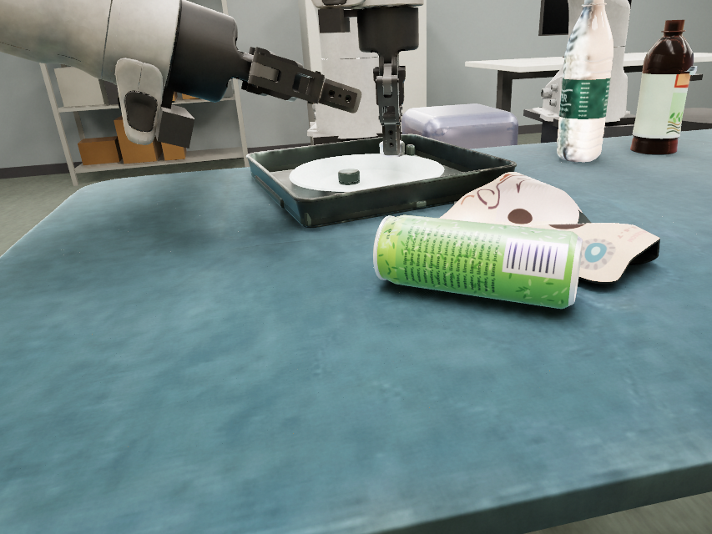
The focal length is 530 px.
Input: Pixel column 40, row 494 further away than the dark brown drink bottle seen at column 664, row 102?
Output: nope
Input: How much distance separates the camera from the water bottle seen at column 589, row 57? [mm]
Output: 706 mm
Input: Estimate how far from the lens the green drink can seen at column 497, row 257 is. [mm]
Output: 360 mm
Input: Figure out whether pixel column 430, row 143 or pixel column 206, row 351 is nearer the camera.
Output: pixel column 206, row 351
Input: Calculate the distance from the green drink can seen at column 497, row 257 to the dark brown drink bottle seen at column 664, row 102. [mm]
Output: 585 mm
Input: How much further from the lens than pixel column 427, row 231 is pixel column 384, row 133? [mm]
Output: 291 mm
Input: please estimate depth for pixel column 195, row 424
[mm]
Output: 284 mm
Input: distance camera pixel column 135, row 271
[mm]
Output: 480 mm
